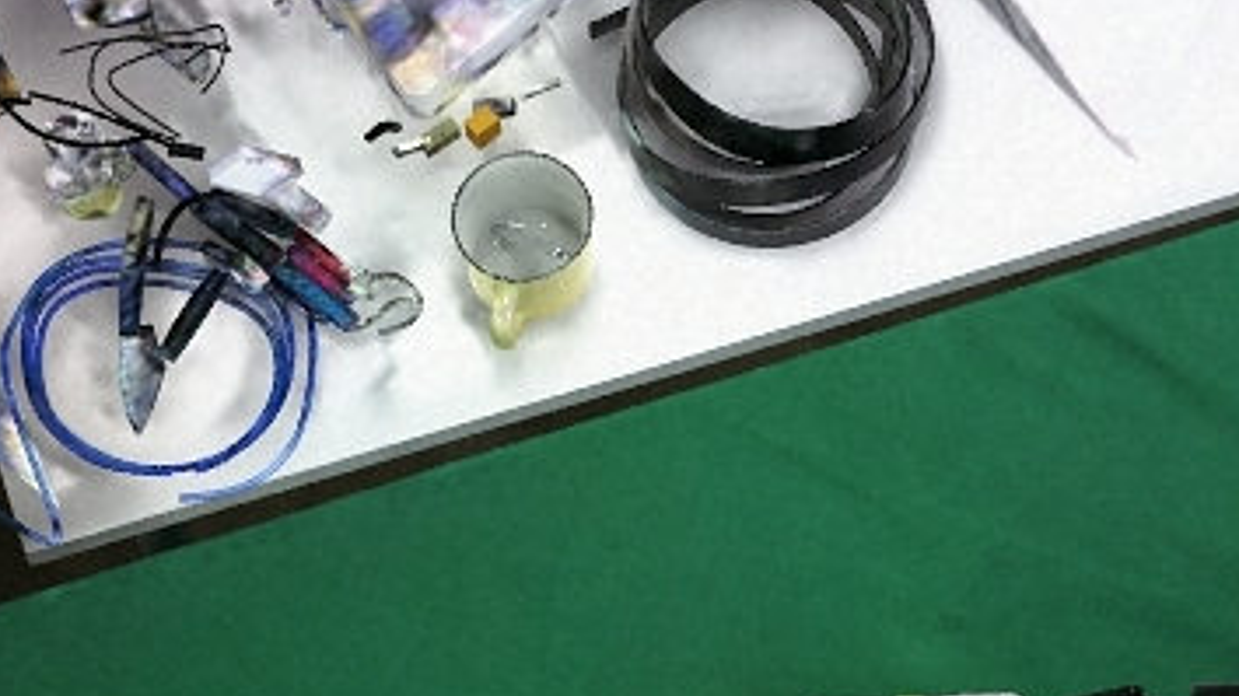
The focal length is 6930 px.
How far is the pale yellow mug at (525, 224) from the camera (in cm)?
478.5
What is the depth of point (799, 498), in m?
4.654
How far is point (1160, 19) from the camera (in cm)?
478.8
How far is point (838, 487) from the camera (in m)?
4.654
